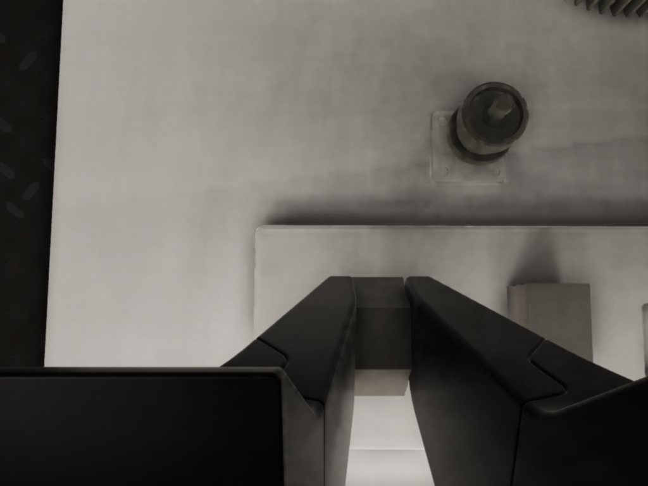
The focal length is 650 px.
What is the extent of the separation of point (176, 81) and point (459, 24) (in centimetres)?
7.2

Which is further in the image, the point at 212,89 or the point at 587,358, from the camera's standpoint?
the point at 212,89

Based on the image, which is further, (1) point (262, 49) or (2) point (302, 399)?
(1) point (262, 49)

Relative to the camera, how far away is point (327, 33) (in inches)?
6.36

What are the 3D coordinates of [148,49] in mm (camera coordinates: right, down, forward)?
(-44, -48, 162)

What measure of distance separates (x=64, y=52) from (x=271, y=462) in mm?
149

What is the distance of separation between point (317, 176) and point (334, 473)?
3.67 inches

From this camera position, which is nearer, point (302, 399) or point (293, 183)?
point (302, 399)

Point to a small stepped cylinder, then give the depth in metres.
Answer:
(481, 121), 0.133 metres

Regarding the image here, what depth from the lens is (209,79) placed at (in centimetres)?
16.1

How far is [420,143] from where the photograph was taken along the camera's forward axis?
158 millimetres

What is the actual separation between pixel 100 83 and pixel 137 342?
0.211 ft

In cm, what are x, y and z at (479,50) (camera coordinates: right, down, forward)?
(3.9, -4.8, 16.1)

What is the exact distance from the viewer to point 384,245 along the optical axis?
148 millimetres

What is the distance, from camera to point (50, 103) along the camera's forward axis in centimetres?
16.7

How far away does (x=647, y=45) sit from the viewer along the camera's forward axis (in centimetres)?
16.1

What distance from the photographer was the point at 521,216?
0.513 ft

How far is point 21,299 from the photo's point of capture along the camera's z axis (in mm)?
161
